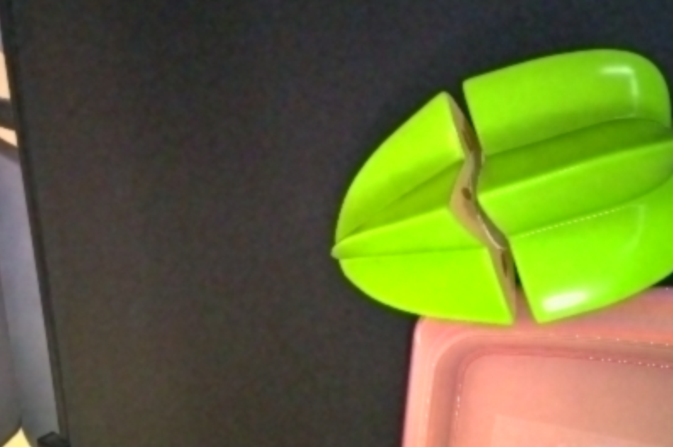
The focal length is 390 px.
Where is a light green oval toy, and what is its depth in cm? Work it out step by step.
Location: (580, 131)
Opposite edges: (557, 54), (626, 297)
Size in the image = √((626 − 557)² + (297 − 54)²) = 253 px
Physical size ≈ 4.5 cm
Depth = focal length × physical size ÷ size in the image = 390 × 4.5 ÷ 253 = 6.9 cm
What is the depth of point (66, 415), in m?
0.23
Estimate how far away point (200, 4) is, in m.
0.14
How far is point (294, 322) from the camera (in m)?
0.14
